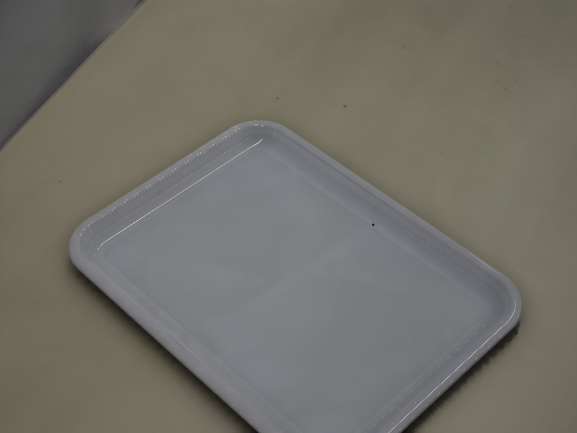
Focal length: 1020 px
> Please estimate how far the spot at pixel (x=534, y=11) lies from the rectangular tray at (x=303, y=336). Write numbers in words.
Four hundred four millimetres.
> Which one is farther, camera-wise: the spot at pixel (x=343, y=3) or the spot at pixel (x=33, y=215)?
The spot at pixel (x=343, y=3).
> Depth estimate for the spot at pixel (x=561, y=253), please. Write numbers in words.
Six hundred ninety-three millimetres.
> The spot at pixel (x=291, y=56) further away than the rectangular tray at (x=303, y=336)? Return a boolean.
True
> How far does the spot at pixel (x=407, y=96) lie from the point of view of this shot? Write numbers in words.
Eight hundred eight millimetres.
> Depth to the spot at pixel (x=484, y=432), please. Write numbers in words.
Five hundred ninety-eight millimetres.
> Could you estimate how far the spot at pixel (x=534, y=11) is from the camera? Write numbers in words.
Eight hundred eighty-five millimetres.
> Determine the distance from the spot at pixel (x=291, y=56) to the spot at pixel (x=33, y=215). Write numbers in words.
Two hundred fifty-six millimetres.
